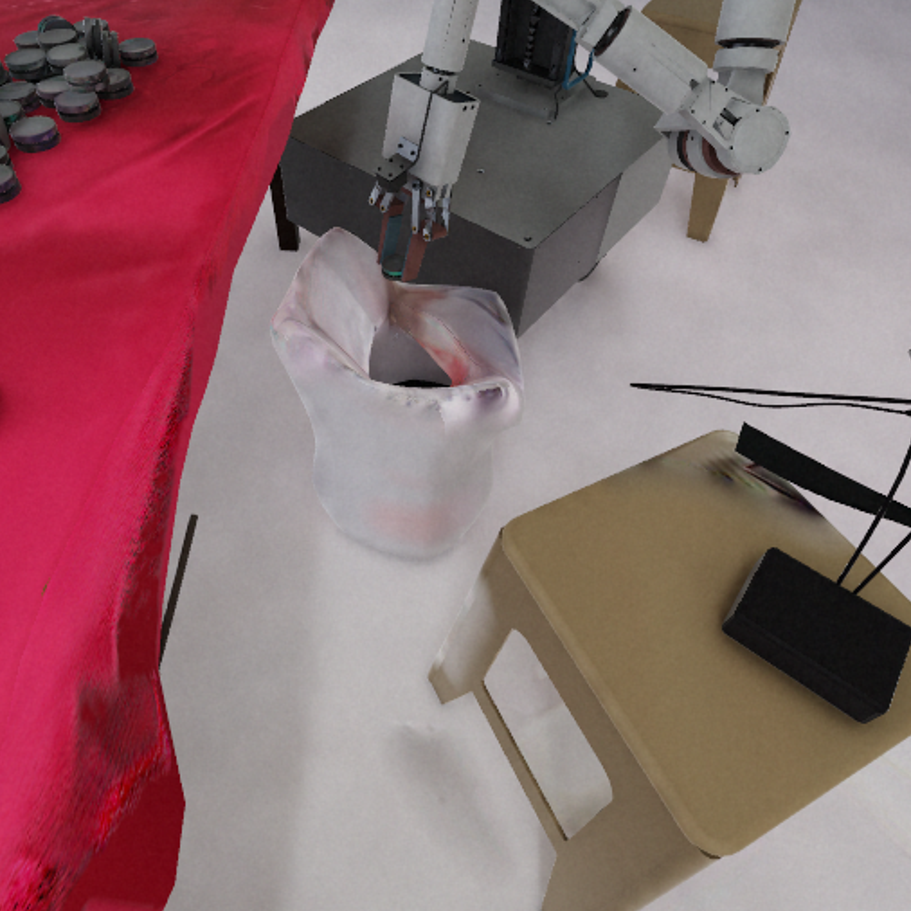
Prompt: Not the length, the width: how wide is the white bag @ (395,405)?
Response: ~12.3 in

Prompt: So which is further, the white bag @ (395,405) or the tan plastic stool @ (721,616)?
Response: the white bag

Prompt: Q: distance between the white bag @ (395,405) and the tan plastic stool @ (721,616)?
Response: ~14.7 in

